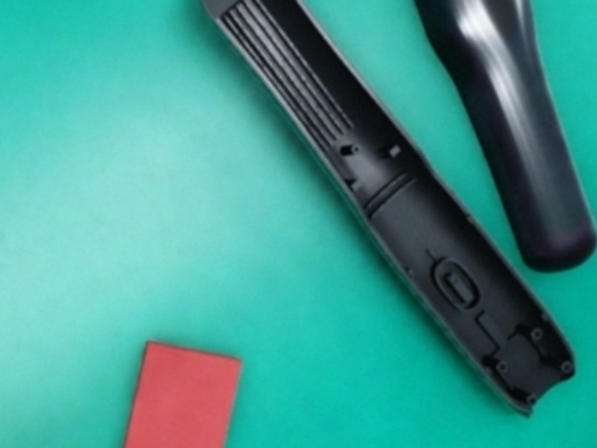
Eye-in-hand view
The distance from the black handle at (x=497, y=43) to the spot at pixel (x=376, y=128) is 5.9 cm.
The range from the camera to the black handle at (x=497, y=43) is 25.4 cm.
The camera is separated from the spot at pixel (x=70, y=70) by 20.4 cm.
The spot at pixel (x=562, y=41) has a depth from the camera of 28.8 cm.
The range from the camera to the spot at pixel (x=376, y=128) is 24.3 cm.
